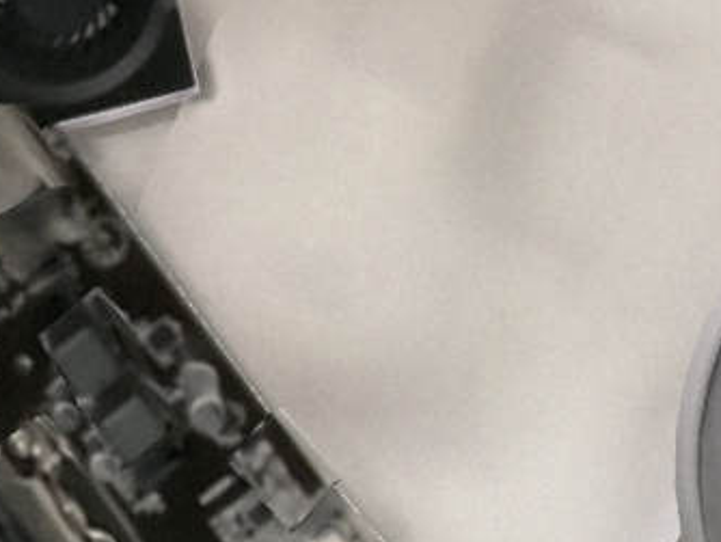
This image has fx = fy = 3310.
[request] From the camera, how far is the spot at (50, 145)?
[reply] 804 millimetres
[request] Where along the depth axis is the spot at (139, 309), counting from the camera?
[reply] 794 millimetres
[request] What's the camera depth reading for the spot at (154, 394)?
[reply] 783 millimetres
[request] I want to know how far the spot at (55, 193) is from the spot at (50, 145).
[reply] 12 millimetres
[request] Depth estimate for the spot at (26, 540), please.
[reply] 784 millimetres
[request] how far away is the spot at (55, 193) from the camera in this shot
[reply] 800 millimetres
